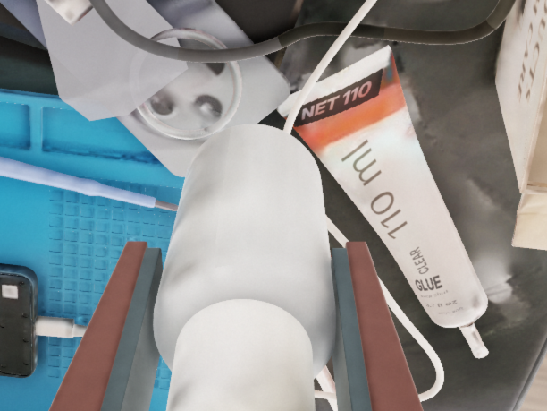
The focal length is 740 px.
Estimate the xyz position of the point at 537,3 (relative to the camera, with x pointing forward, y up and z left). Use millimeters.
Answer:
(275, 76, -99)

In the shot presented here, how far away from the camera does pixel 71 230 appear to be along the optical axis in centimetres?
40.7

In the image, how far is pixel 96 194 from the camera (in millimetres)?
384

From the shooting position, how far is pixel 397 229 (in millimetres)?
383

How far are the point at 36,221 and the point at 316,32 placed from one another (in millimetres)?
187

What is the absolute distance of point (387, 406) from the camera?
4.50 inches

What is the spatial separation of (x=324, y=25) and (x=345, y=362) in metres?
0.231

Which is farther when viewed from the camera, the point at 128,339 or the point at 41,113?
the point at 41,113

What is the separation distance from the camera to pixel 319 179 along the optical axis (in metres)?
0.188

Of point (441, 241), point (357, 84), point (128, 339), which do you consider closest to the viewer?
point (128, 339)

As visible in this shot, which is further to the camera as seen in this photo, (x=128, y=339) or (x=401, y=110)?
(x=401, y=110)

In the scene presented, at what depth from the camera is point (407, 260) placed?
38.9 centimetres

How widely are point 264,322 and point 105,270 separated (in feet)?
1.002

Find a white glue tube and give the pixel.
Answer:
[335, 115]

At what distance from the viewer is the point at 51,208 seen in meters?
0.401

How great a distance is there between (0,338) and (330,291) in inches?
13.39

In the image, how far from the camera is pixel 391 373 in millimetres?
120

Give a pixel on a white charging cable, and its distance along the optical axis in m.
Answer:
(357, 20), 0.321 m

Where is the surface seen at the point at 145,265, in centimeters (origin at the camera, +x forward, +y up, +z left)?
(14.8, -1.2, 2.5)
